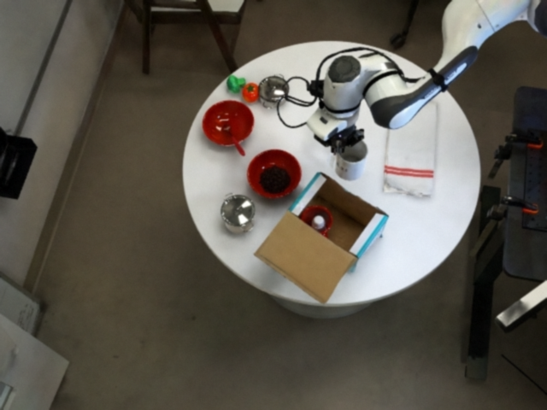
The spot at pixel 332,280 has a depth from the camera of 1.81 metres.
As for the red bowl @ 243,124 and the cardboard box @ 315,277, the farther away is the red bowl.
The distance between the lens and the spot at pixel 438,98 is 2.21 metres.
